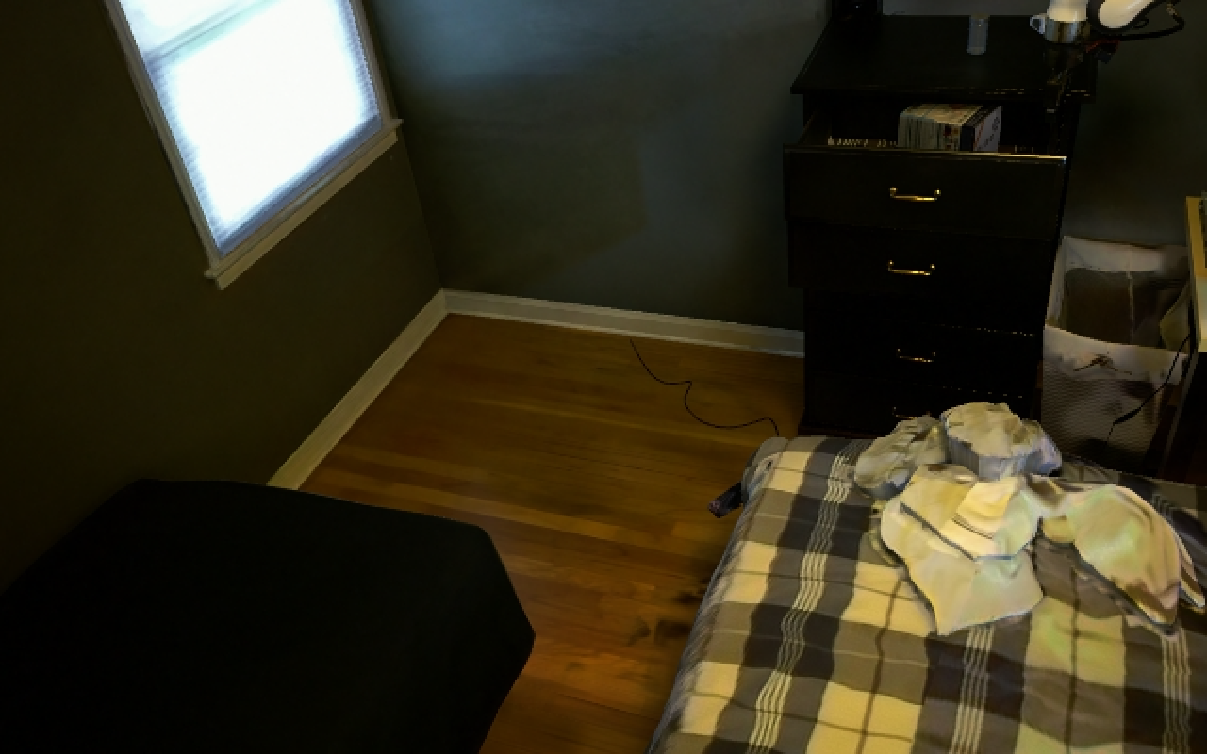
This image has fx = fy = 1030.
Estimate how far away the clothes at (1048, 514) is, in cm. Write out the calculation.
True size ≈ 51.1 cm
Opposite edges: (880, 523), (1155, 509)
Size in pixels = √((1155 - 880)² + (523 - 509)²) = 275 px
Distance from the camera = focal length × true size / size in pixels = 1030 × 51.1 / 275 = 191.4 cm
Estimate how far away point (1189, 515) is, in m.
2.02
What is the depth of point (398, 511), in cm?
248.1
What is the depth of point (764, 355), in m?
3.63
